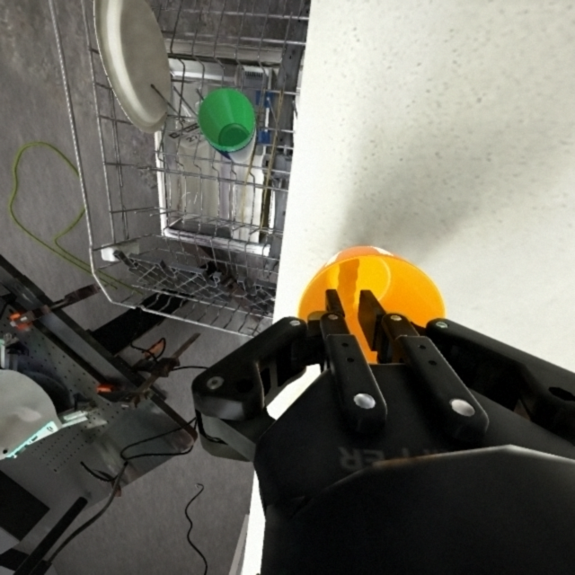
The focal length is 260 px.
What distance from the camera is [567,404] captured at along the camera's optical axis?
2.95 inches

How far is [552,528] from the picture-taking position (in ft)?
0.095

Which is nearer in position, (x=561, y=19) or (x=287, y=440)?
(x=287, y=440)

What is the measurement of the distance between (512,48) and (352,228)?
13.1 cm

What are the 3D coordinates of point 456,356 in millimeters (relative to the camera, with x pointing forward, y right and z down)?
(119, 76, 31)

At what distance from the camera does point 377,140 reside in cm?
18.0

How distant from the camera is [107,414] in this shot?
563mm

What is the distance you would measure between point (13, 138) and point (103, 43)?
1.398 meters

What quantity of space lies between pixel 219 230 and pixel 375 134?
0.816 metres

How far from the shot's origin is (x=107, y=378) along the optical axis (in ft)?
1.766

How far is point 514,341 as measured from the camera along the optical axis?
213 millimetres

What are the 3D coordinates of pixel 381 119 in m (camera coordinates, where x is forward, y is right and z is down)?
(0.175, 0.062, -0.111)

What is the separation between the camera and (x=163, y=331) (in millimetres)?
1443

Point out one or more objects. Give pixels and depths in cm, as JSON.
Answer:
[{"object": "white plate", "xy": [131, 75], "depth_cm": 34.3}, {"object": "dishwasher rack", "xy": [274, 165], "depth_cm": 46.2}]

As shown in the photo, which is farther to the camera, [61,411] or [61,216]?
[61,216]

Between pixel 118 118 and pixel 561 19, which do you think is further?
pixel 118 118

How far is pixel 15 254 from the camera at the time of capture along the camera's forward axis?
1440mm

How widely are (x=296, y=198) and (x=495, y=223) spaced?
0.141m
